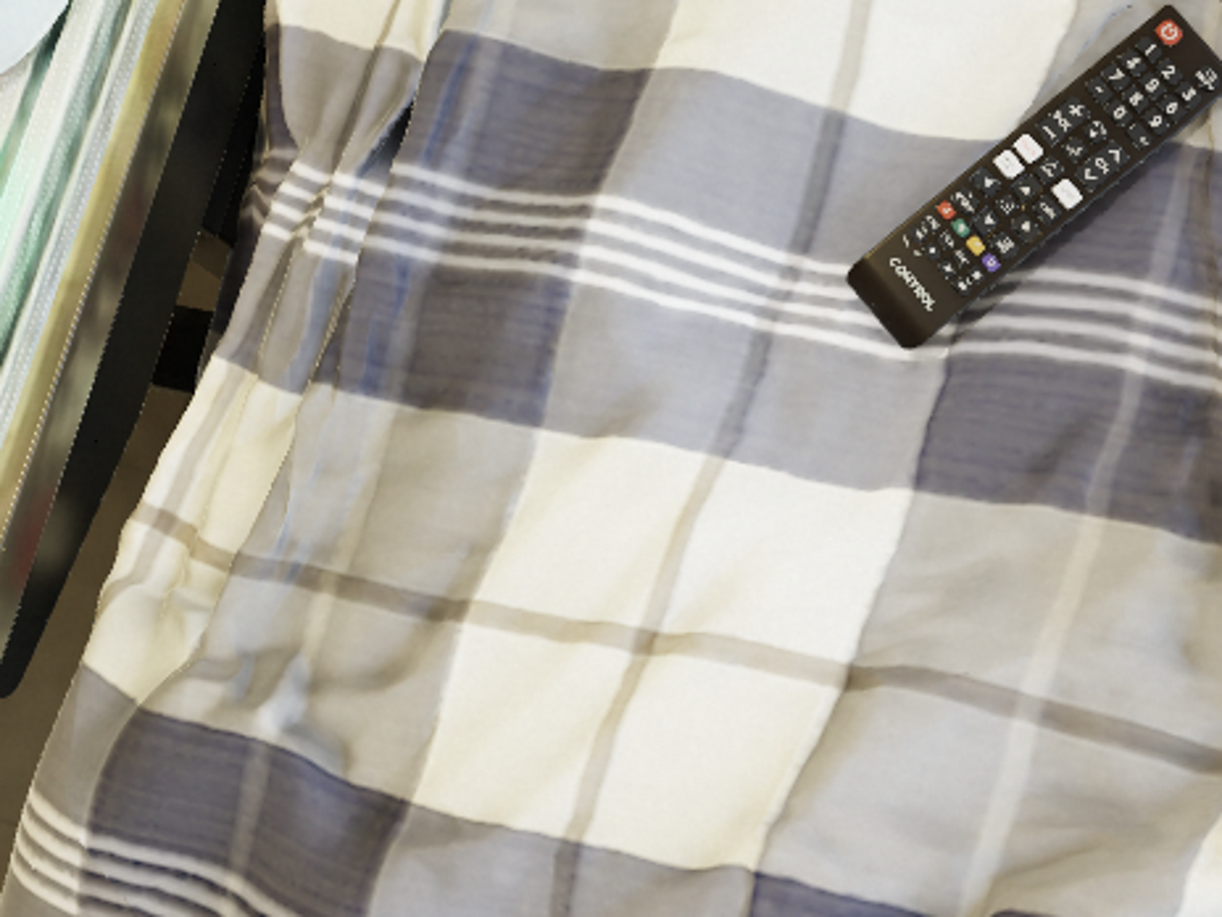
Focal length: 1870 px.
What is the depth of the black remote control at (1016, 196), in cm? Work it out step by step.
True size ≈ 17.0 cm
Edge pixels: (872, 315), (1204, 42)
Size in pixels = √((1204 - 872)² + (315 - 42)²) = 430 px
Depth = focal length · true size / size in pixels = 1870 · 17.0 / 430 = 73.9 cm
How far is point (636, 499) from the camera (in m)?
0.732
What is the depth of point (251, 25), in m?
0.922
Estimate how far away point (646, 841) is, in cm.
68.4
